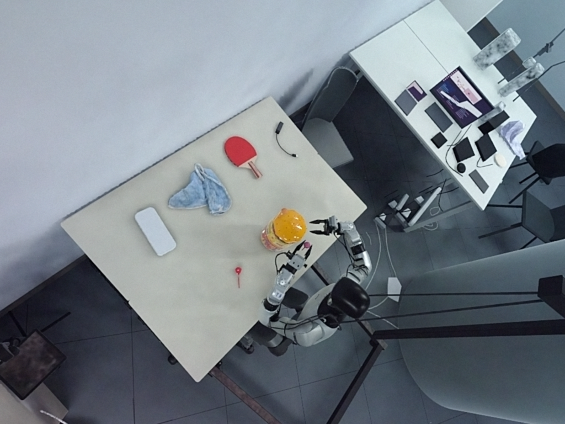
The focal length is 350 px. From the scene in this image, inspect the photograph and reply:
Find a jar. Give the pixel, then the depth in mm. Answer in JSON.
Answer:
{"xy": [272, 243], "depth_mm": 1552}

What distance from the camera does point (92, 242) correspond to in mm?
1342

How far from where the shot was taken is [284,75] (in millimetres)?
1890

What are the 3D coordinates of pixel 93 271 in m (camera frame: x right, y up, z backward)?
(-1.094, -0.344, -2.019)

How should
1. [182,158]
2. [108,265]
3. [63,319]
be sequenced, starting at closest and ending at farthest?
[108,265]
[182,158]
[63,319]

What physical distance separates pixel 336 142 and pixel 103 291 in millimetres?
1789

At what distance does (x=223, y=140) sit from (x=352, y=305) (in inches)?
40.41

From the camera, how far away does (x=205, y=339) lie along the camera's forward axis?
1393 millimetres

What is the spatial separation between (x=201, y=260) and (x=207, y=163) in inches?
18.45

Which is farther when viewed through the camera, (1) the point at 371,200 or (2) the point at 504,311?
(1) the point at 371,200

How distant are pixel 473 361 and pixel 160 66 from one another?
2.352 metres

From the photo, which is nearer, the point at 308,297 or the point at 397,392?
the point at 308,297

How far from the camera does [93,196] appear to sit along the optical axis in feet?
4.545

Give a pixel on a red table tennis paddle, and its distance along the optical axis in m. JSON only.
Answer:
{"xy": [240, 157], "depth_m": 1.727}

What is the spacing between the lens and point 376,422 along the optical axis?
2426 mm

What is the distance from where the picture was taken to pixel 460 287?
7.829ft

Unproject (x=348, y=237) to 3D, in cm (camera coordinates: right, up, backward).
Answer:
(30.2, -11.5, -159.9)

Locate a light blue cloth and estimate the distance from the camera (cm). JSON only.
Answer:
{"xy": [202, 196], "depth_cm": 157.1}

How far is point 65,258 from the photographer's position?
179.3 centimetres

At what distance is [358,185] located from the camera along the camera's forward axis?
3.092 m
